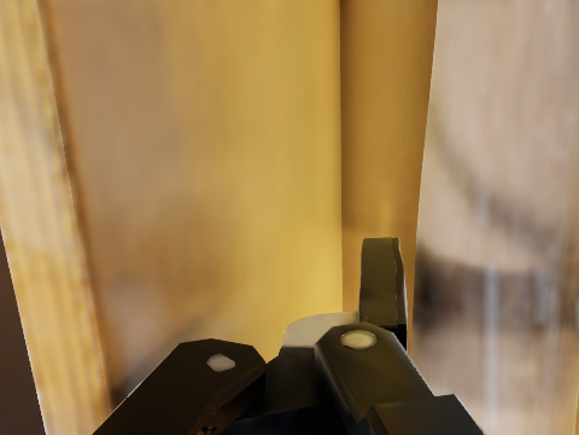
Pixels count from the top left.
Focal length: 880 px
What forward advance puts the fingertips level with the surface at <326, 222>? Round it.

Roughly 2 cm

If the gripper were to line up with the surface at <326, 222>, would it shift left or right?

Left

